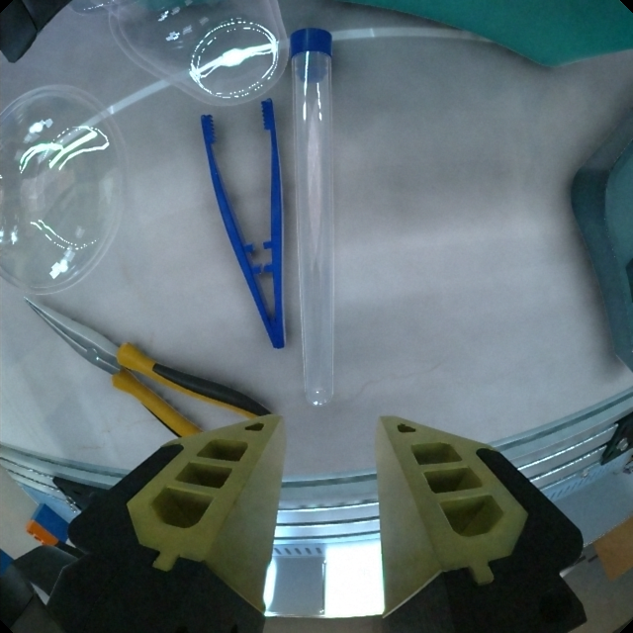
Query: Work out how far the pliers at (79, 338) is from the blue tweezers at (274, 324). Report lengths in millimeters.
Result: Approximately 108 millimeters
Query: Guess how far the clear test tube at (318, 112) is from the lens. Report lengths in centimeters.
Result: Approximately 8.4 centimeters
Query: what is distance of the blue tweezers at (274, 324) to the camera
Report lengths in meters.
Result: Approximately 0.123 meters
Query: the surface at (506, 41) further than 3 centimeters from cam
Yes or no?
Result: Yes
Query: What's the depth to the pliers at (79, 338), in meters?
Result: Approximately 0.125 meters
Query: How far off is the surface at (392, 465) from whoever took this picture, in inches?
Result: Approximately 2.6 inches
